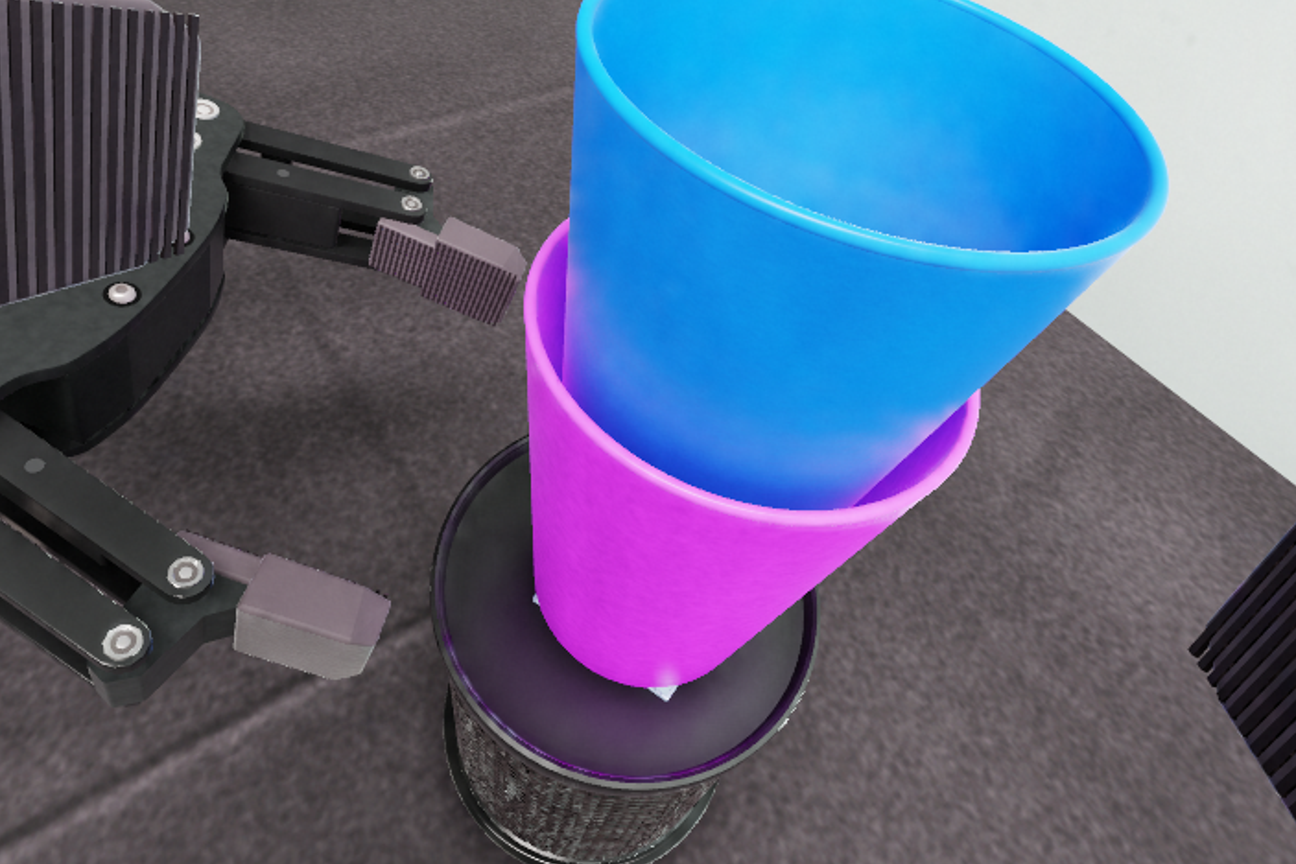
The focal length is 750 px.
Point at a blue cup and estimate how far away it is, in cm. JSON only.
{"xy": [863, 135], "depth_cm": 10.9}
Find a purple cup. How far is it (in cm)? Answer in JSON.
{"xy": [629, 608], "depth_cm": 11.6}
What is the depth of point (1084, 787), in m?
0.239
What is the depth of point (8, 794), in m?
0.208
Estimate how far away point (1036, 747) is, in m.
0.245
